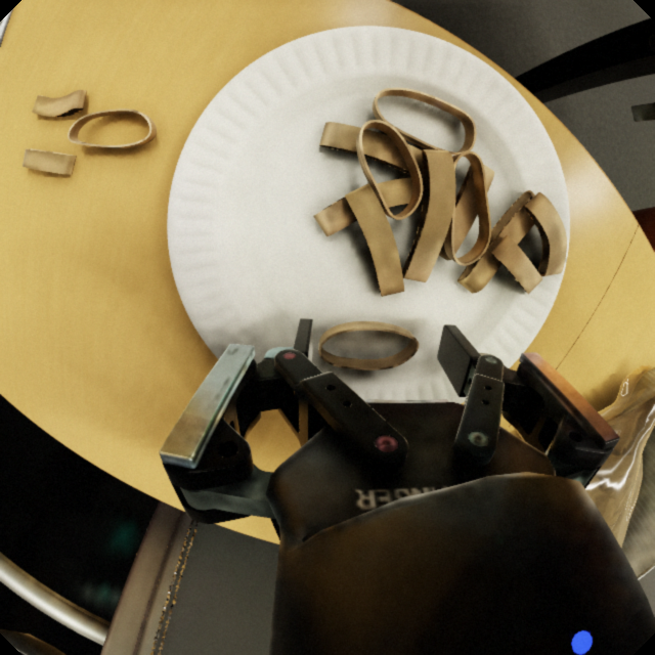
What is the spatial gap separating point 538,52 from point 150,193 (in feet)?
4.170

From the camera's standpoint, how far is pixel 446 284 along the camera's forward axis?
166mm

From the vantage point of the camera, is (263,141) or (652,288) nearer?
(263,141)

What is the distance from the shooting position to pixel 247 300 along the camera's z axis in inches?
6.48

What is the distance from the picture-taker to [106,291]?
0.556 ft

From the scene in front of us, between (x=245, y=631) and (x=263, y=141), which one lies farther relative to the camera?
(x=245, y=631)

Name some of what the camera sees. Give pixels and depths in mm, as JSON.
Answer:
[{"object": "rubber band", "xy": [322, 354], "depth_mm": 170}, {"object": "rubber bands", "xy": [470, 127], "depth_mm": 120}]

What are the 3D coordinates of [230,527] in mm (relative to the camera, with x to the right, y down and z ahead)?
(-106, 219, 277)

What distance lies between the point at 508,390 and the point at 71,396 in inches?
12.87

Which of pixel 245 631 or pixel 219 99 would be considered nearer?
pixel 219 99

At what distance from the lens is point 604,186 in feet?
0.444

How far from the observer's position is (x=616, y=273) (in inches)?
6.30

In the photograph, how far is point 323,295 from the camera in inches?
6.68

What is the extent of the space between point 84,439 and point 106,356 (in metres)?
0.130

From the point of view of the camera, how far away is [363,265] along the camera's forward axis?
0.163m

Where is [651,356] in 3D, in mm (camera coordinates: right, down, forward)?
(334, 30, 191)

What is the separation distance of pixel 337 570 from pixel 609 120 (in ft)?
4.913

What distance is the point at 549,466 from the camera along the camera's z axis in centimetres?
6.7
